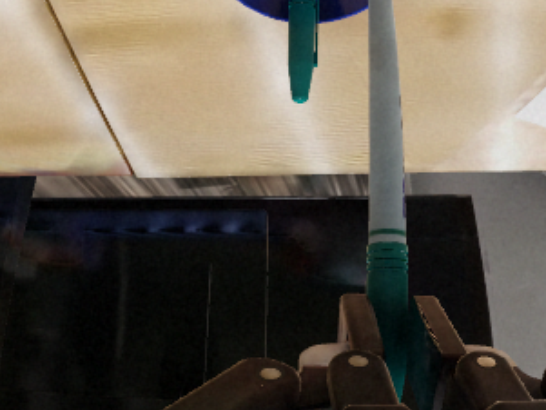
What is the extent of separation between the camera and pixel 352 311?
0.488ft

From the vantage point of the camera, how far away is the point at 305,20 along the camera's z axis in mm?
251

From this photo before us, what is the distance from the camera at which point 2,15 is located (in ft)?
1.25

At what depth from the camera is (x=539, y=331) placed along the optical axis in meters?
1.46

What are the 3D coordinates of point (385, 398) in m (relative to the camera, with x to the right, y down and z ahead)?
(0.021, 0.035, 0.105)

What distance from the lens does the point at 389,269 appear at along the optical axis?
162 mm

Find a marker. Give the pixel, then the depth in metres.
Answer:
(380, 164), 0.171 metres

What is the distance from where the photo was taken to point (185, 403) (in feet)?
0.33

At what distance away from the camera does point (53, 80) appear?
17.54 inches

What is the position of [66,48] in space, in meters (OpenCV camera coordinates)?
(-0.153, -0.116, 0.413)

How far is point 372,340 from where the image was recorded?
0.13 m
